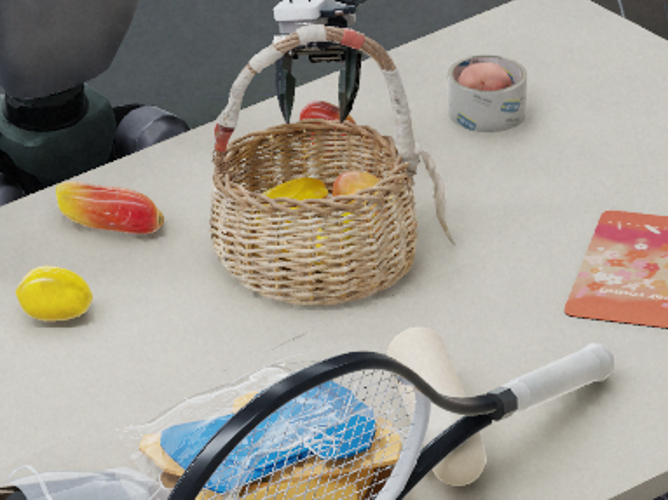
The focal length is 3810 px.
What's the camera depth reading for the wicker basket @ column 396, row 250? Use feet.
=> Estimated at 12.5 feet.
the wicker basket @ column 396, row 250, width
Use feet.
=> About 0.7 feet, judging by the image.
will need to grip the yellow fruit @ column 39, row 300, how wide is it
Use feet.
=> That'd be about 0.2 feet.
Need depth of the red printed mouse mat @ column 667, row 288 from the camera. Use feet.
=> Approximately 12.5 feet.
